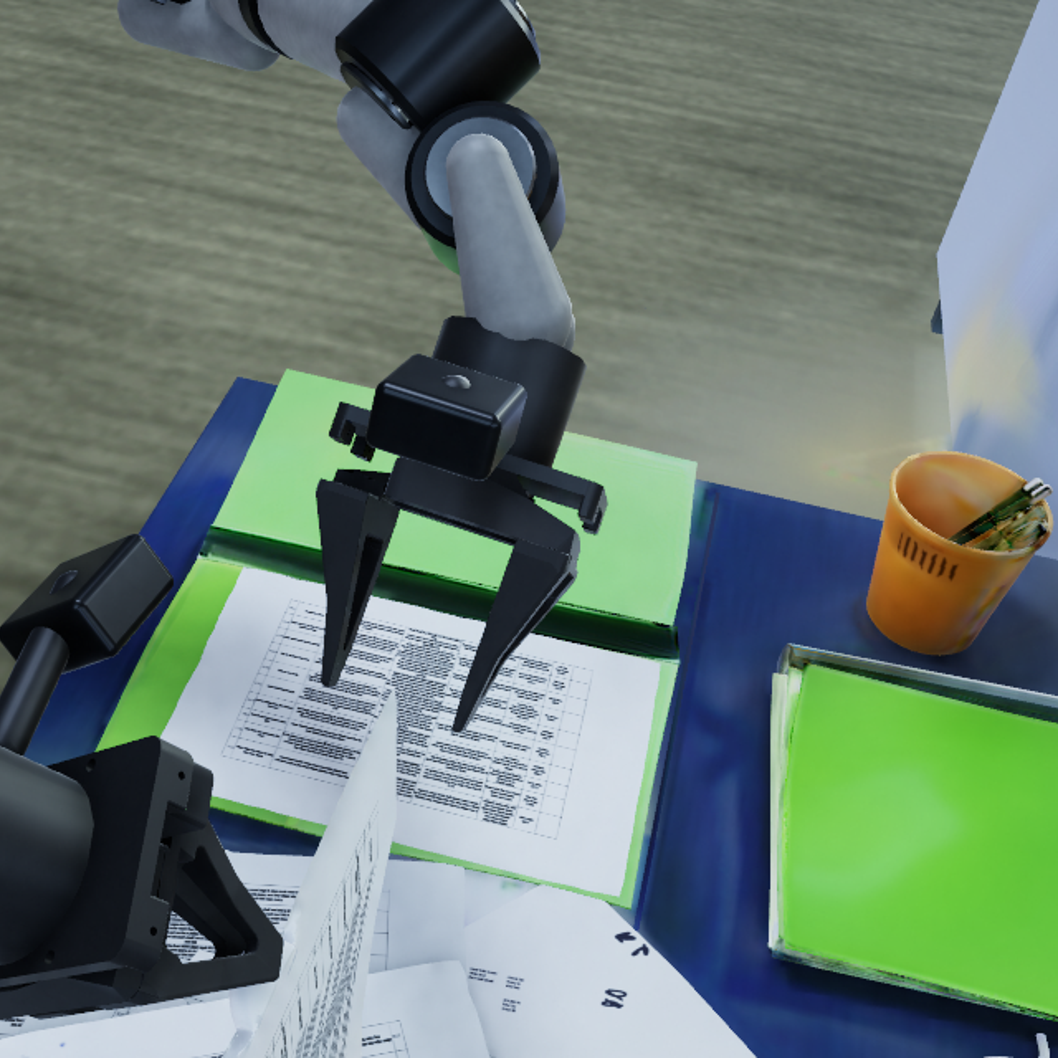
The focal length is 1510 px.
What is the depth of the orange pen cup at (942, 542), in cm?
114.0
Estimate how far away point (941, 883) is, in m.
0.973
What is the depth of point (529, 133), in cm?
55.8
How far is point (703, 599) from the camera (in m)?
1.192
